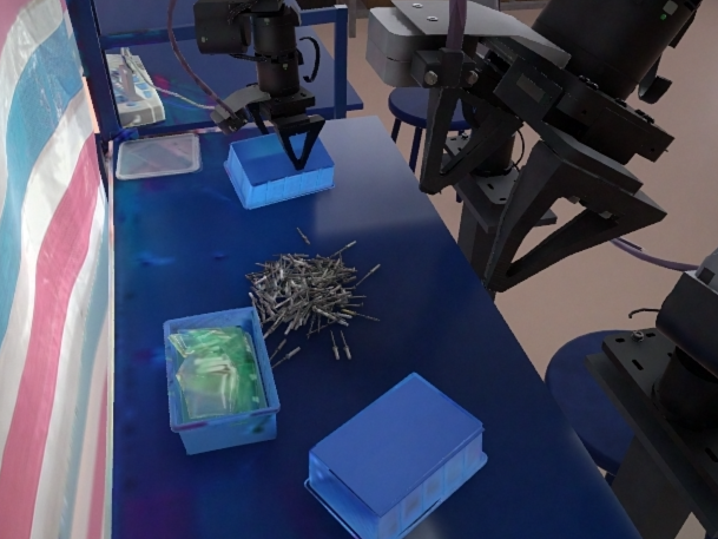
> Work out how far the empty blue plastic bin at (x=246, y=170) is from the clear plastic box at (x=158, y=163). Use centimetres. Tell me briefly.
Straight line: 20.0 cm.
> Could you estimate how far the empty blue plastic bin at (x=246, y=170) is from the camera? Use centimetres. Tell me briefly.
Estimated at 92.5 cm.
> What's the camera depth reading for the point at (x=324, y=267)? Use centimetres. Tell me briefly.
Roughly 83.4 cm from the viewpoint.
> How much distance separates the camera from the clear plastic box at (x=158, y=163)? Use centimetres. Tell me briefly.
Close to 103.9 cm.
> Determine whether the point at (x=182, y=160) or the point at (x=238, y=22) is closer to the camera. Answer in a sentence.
The point at (x=238, y=22) is nearer the lens.
